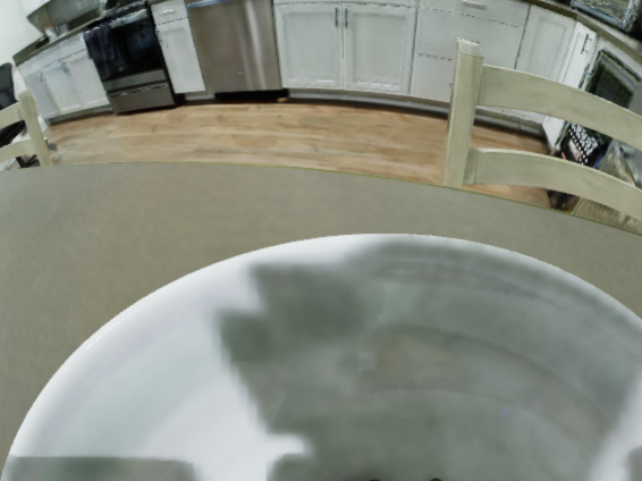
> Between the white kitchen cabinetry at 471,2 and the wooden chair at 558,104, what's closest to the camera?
wooden chair
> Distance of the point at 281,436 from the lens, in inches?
3.1
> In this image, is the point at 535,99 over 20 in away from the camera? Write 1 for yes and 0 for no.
0
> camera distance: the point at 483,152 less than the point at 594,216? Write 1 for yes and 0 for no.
1
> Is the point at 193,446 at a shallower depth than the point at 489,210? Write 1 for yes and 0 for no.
1
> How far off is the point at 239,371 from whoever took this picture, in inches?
2.7
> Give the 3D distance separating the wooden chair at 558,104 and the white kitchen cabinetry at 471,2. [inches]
63.1
